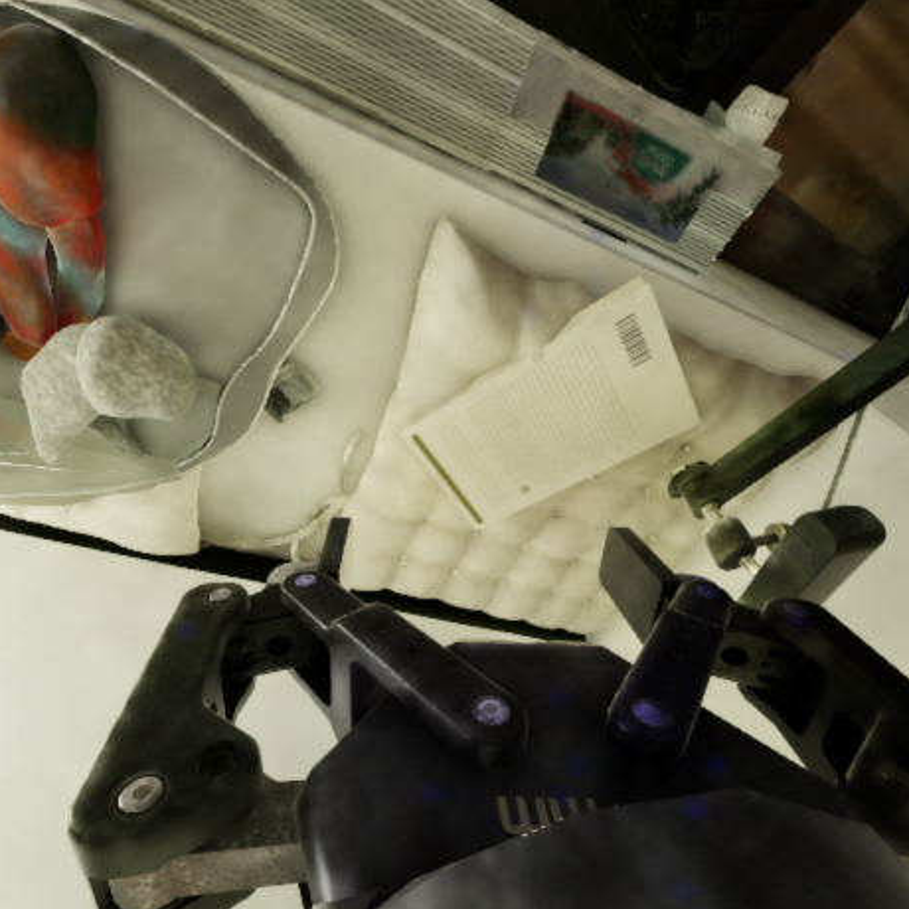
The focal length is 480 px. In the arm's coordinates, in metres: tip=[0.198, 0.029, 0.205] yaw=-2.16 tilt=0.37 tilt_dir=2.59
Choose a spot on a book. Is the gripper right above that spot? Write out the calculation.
Book: at (516, 457)
Spot straight below the gripper: (441, 280)
Gap right in the image ≈ 0.080 m
Gap up in the image ≈ -0.139 m
Image right, in the arm's axes = (cos(yaw), sin(yaw)) = (cos(-2.16), sin(-2.16)) = (-0.556, -0.831)
Image up, in the arm's axes = (-sin(yaw), cos(yaw)) = (0.831, -0.556)
Move = gap right · image right + gap up · image up = 0.080 · (-0.556, -0.831) + (-0.139) · (0.831, -0.556) = (-0.160, 0.011) m
Goal = tip + move = (0.198, 0.029) + (-0.160, 0.011) = (0.038, 0.040) m
Distance to move = √((-0.160)² + 0.011²) = 0.160 m
Lined up (within 0.02 m)? 0.160 ≥ 0.02, so no
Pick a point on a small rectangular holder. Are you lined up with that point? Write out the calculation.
Small rectangular holder: at (289, 390)
Spot straight below the gripper: (441, 280)
Gap right in the image ≈ -0.137 m
Gap up in the image ≈ -0.122 m
Image right, in the arm's axes = (cos(yaw), sin(yaw)) = (cos(-2.16), sin(-2.16)) = (-0.556, -0.831)
Image up, in the arm's axes = (-sin(yaw), cos(yaw)) = (0.831, -0.556)
Move = gap right · image right + gap up · image up = -0.137 · (-0.556, -0.831) + (-0.122) · (0.831, -0.556) = (-0.025, 0.182) m
Goal = tip + move = (0.198, 0.029) + (-0.025, 0.182) = (0.173, 0.211) m
Distance to move = √((-0.025)² + 0.182²) = 0.184 m
Lined up (within 0.02 m)? 0.184 ≥ 0.02, so no
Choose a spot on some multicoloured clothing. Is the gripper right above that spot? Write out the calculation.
Multicoloured clothing: at (62, 165)
Spot straight below the gripper: (441, 280)
Gap right in the image ≈ -0.220 m
Gap up in the image ≈ 0.068 m
Image right, in the arm's axes = (cos(yaw), sin(yaw)) = (cos(-2.16), sin(-2.16)) = (-0.556, -0.831)
Image up, in the arm's axes = (-sin(yaw), cos(yaw)) = (0.831, -0.556)
Move = gap right · image right + gap up · image up = -0.220 · (-0.556, -0.831) + 0.068 · (0.831, -0.556) = (0.179, 0.145) m
Goal = tip + move = (0.198, 0.029) + (0.179, 0.145) = (0.377, 0.174) m
Distance to move = √(0.179² + 0.145²) = 0.230 m
Lined up (within 0.02 m)? 0.230 ≥ 0.02, so no
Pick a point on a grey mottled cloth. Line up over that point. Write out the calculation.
Grey mottled cloth: at (113, 352)
Spot straight below the gripper: (441, 280)
Gap right in the image ≈ -0.220 m
Gap up in the image ≈ -0.030 m
Image right, in the arm's axes = (cos(yaw), sin(yaw)) = (cos(-2.16), sin(-2.16)) = (-0.556, -0.831)
Image up, in the arm's axes = (-sin(yaw), cos(yaw)) = (0.831, -0.556)
Move = gap right · image right + gap up · image up = -0.220 · (-0.556, -0.831) + (-0.030) · (0.831, -0.556) = (0.097, 0.199) m
Goal = tip + move = (0.198, 0.029) + (0.097, 0.199) = (0.295, 0.228) m
Distance to move = √(0.097² + 0.199²) = 0.221 m
Already lined up (within 0.02 m)? 0.221 ≥ 0.02, so no
